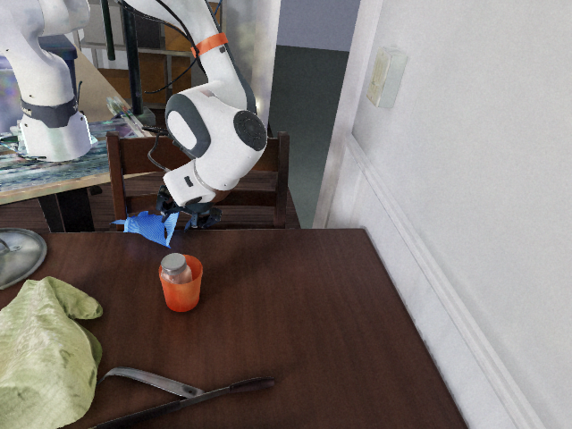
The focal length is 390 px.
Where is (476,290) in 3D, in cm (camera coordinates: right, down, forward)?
(30.4, 12.0, 62.4)

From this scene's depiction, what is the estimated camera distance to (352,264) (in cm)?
89.9

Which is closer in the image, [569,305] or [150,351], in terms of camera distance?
[569,305]

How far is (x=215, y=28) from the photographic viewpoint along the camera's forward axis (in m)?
0.686

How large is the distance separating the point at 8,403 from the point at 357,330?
0.556 m

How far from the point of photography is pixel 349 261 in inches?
35.70

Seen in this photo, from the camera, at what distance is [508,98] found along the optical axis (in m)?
0.559

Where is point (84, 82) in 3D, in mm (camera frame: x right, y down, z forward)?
(-779, -510, 1512)

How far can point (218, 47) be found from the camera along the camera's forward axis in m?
0.694

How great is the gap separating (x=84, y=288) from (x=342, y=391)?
517 mm

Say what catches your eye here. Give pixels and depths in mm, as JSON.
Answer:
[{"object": "utensil", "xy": [160, 381], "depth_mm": 618}, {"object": "blue towel", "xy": [132, 224], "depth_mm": 862}, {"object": "orange cup", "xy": [177, 292], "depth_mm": 694}]

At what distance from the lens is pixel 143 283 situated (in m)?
0.780

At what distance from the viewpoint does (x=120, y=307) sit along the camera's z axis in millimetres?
729

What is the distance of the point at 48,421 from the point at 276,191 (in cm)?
64.9

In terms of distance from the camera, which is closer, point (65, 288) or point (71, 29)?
point (65, 288)

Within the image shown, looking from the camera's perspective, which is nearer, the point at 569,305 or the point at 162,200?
the point at 569,305

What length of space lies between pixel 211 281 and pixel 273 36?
2.083m

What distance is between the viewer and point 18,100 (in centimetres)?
107.6
